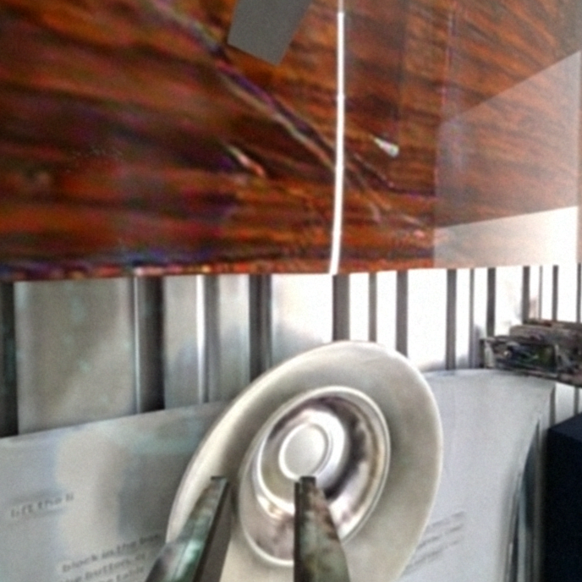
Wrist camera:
* **camera range to pixel (149,55):** 9 centimeters
* **the sheet at (492,371) depth estimate:** 17 centimeters
* **depth reading for pixel (21,63):** 8 centimeters
* **pixel (94,240) z distance from camera:** 9 centimeters
